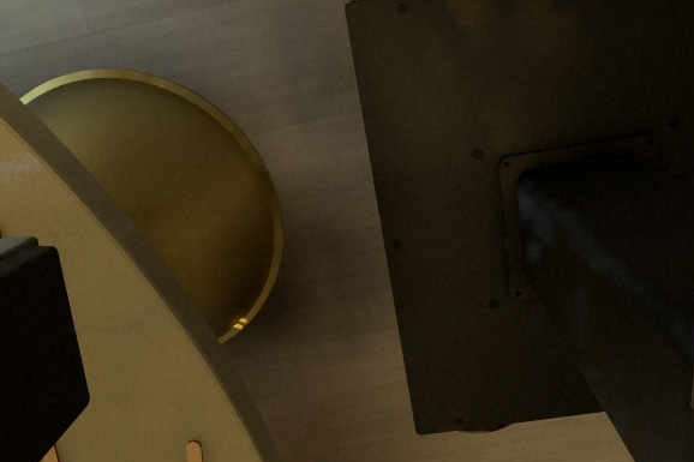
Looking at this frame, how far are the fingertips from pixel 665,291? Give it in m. Distance from the claw tips to pixel 665,291 is estimated at 0.300 m.
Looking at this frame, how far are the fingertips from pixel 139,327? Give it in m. Distance from the claw tips to pixel 139,327 is estimated at 0.163 m.
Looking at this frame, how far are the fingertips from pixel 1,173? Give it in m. Distance from the claw tips to pixel 1,173 is estimated at 0.176 m.
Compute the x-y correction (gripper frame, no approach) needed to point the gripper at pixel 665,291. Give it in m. The in-plane displacement from the gripper axis to pixel 665,291 amounts to 0.154 m to the right and 0.094 m down.
